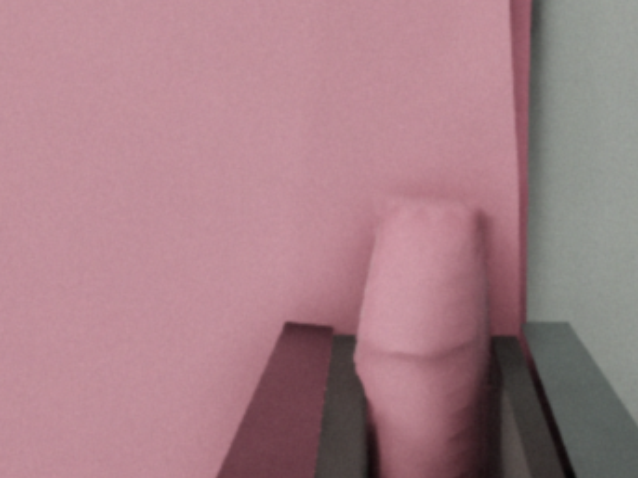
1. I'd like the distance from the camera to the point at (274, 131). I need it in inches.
3.2
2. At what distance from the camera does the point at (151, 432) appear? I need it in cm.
9.5
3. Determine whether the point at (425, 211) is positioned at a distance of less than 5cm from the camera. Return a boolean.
false
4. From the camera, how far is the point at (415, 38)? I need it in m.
0.077
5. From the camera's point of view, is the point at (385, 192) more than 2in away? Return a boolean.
true
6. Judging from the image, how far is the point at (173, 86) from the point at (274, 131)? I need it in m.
0.009
